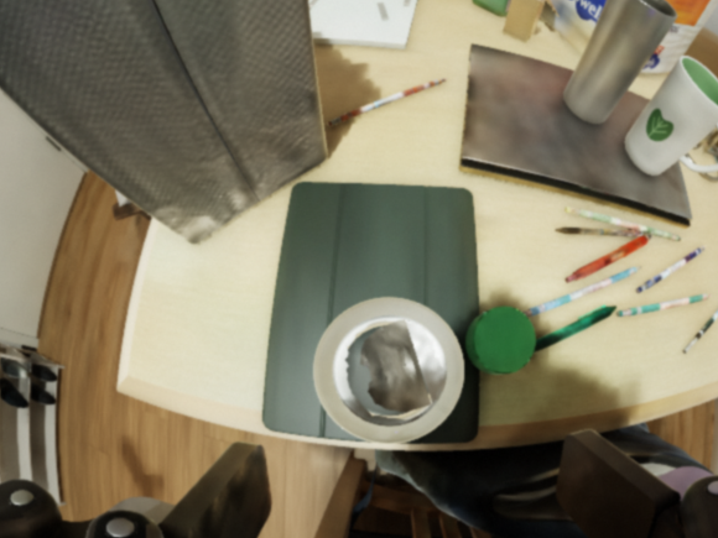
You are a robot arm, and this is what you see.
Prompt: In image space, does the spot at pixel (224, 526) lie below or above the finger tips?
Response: below

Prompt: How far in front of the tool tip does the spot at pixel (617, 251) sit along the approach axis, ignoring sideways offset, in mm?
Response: about 242mm

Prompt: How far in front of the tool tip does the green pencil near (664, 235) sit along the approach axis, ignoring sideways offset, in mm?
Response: about 250mm

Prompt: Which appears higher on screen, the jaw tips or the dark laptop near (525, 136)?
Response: the dark laptop near (525, 136)

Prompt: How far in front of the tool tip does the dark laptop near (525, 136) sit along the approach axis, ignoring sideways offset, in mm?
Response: about 269mm

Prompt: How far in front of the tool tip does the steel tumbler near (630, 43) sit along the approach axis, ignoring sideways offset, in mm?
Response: about 144mm

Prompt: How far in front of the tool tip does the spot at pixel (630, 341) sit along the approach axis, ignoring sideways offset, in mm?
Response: about 225mm

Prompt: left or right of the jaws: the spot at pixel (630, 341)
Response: right

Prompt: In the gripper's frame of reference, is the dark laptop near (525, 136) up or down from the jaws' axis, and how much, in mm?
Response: up by 215mm

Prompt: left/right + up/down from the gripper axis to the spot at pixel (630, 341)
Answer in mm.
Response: right by 263mm / down by 29mm

